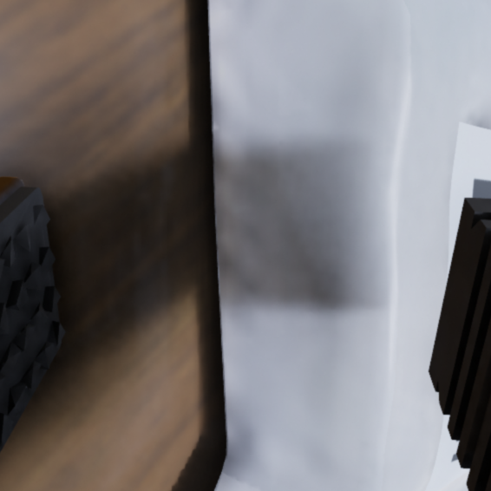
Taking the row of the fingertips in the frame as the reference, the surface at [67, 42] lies above it.
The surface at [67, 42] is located 0.044 m from the end effector's fingertips.
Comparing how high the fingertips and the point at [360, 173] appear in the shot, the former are lower.
